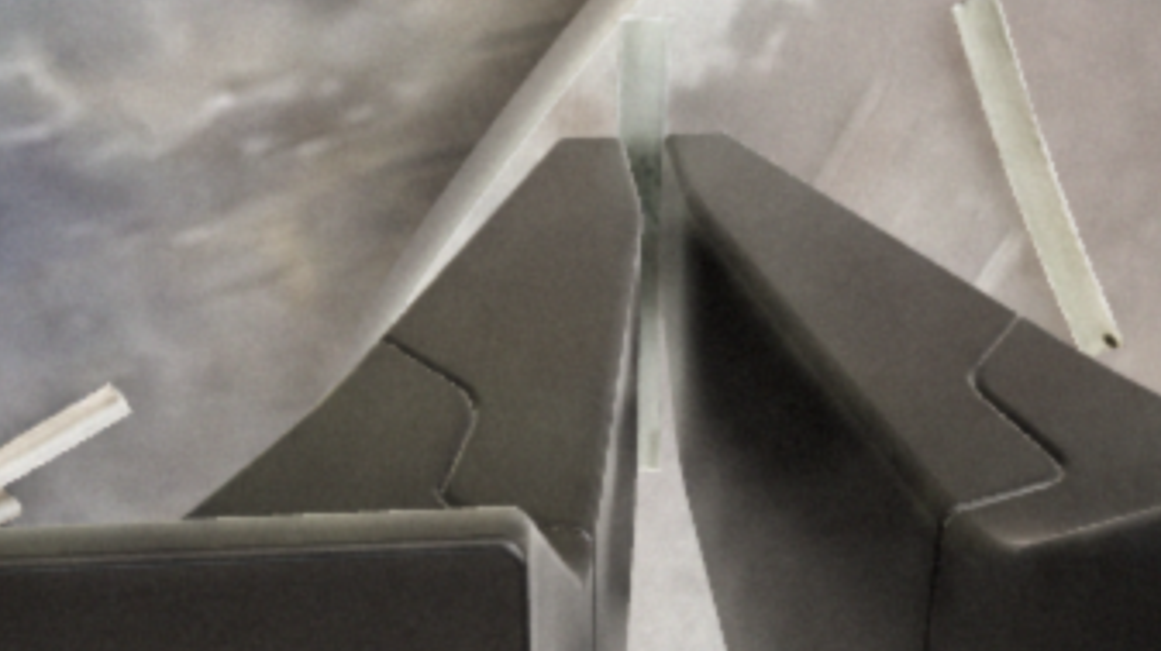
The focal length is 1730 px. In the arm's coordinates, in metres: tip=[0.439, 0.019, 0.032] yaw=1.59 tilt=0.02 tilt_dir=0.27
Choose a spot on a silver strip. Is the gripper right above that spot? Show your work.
Silver strip: pixel (983, 36)
Going straight down, the gripper lands at: (606, 85)
Error right in the picture ~ 0.028 m
Error up in the picture ~ 0.003 m
Picture right, in the arm's axes = (cos(yaw), sin(yaw)) = (cos(1.59), sin(1.59)) = (-0.019, 1.000)
Picture up, in the arm's axes = (-sin(yaw), cos(yaw)) = (-1.000, -0.019)
Move = error right * picture right + error up * picture up = 0.028 * (-0.019, 1.000) + 0.003 * (-1.000, -0.019) = (-0.004, 0.028) m
Goal = tip + move = (0.439, 0.019) + (-0.004, 0.028) = (0.435, 0.047) m
Distance to move = sqrt((-0.004)**2 + 0.028**2) = 0.028 m
Lined up (within 0.02 m)? 0.028 >= 0.02, so no
